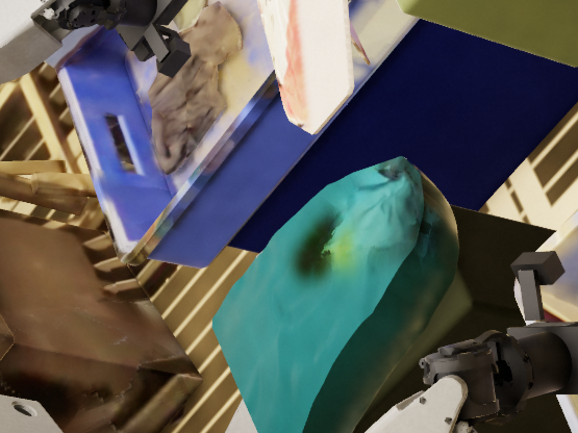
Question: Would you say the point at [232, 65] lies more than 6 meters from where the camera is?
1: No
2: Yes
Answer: 1

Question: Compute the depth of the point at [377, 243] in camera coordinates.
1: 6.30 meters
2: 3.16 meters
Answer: 2

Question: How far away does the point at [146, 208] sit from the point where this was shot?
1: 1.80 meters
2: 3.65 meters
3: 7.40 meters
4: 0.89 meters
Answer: 2

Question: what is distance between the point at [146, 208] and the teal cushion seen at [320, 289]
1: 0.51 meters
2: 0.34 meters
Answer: 1

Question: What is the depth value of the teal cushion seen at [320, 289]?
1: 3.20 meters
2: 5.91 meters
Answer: 1

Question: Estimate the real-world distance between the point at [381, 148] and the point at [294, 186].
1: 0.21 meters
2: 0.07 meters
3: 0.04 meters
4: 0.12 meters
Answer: 4

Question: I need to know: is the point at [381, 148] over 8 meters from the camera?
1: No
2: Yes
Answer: 1

